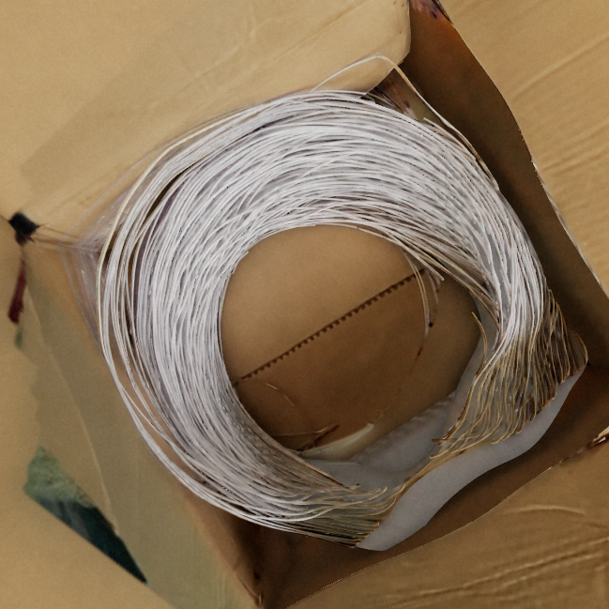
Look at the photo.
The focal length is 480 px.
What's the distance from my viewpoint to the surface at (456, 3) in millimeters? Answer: 294 millimeters.
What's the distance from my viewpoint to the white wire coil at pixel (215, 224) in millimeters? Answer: 382 millimeters.
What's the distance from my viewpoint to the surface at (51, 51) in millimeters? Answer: 311 millimeters.
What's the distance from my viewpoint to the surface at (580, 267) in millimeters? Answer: 289 millimeters.
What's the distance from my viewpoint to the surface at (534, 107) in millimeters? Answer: 279 millimeters.
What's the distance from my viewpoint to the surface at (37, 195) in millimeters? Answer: 338 millimeters.
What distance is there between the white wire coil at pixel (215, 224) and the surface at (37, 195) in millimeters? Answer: 111 millimeters.
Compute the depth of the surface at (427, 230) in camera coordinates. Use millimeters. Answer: 365 millimeters.
